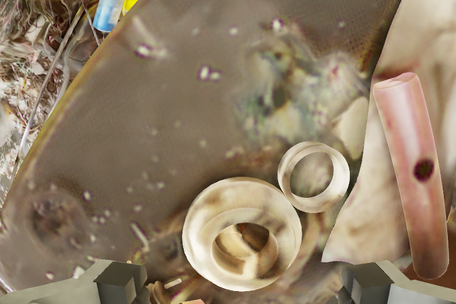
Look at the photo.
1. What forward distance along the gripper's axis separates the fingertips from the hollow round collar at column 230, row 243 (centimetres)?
The hollow round collar at column 230, row 243 lies ahead of the gripper tips, along the gripper axis, by 4.0 cm.
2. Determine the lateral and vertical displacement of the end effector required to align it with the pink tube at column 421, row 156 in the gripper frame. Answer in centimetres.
Aligning the claw with the pink tube at column 421, row 156 in the end effector's frame takes 6.3 cm right and 3.9 cm up.
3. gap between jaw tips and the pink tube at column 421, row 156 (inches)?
The gap between the jaw tips and the pink tube at column 421, row 156 is about 2.9 in.
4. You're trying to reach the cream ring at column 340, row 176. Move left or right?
Horizontally, the cream ring at column 340, row 176 is offset from the gripper to the right.
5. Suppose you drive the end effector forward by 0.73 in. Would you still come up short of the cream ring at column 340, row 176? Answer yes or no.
Yes.
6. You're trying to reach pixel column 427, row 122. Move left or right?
Relative to my fingers, pixel column 427, row 122 is on my right.
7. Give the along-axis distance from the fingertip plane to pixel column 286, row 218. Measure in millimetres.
The gripper's remaining advance to be level with pixel column 286, row 218 is 27 mm.
